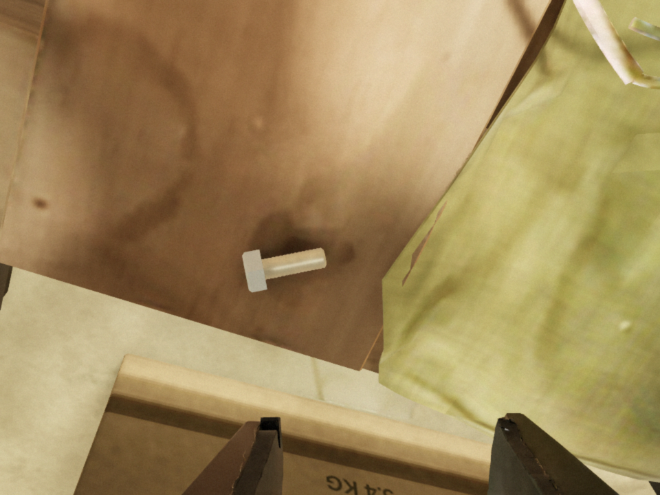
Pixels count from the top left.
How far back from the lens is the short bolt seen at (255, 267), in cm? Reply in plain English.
The short bolt seen at (255, 267) is at a depth of 15.1 centimeters.
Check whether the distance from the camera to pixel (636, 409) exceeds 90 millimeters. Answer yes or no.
yes
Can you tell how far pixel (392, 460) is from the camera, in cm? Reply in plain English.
The range from the camera to pixel (392, 460) is 53.0 centimeters.
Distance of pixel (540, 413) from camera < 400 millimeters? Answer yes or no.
yes
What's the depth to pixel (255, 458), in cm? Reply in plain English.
The z-distance from the camera to pixel (255, 458) is 8.5 centimeters.
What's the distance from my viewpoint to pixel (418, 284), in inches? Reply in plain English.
From where the picture was taken, pixel (418, 284) is about 6.6 inches away.
